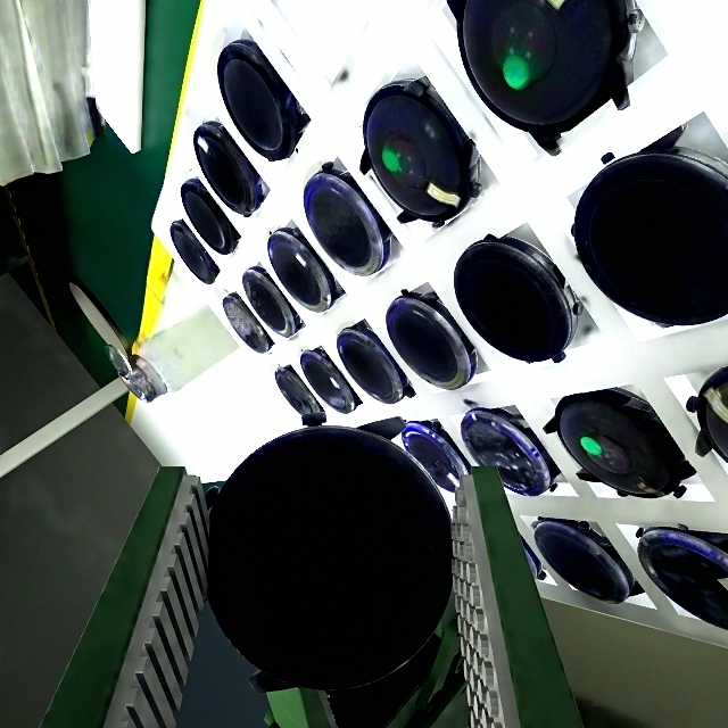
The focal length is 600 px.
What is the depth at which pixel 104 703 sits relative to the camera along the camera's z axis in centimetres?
7.9

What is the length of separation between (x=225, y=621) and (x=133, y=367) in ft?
1.564

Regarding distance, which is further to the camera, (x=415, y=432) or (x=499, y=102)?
(x=415, y=432)

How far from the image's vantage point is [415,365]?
0.964ft

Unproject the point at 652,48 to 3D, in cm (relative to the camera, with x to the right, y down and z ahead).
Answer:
(6.9, -7.6, 14.5)

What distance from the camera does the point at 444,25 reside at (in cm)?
18.0

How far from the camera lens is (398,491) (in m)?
0.119

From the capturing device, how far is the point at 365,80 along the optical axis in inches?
8.19

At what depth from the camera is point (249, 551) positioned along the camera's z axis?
11.8 centimetres

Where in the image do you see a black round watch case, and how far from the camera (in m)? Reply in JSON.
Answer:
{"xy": [617, 436], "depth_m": 0.217}

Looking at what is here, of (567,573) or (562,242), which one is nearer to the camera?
(562,242)

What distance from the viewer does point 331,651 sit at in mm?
115

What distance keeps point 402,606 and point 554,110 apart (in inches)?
5.11

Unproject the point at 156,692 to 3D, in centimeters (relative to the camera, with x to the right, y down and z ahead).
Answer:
(-3.0, 4.8, 8.8)

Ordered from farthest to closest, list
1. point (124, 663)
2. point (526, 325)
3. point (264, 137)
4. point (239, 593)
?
point (264, 137) > point (526, 325) > point (239, 593) > point (124, 663)

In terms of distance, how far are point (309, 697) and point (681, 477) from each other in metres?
0.143

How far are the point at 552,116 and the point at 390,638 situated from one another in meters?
0.136

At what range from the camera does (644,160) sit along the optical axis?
15.0cm
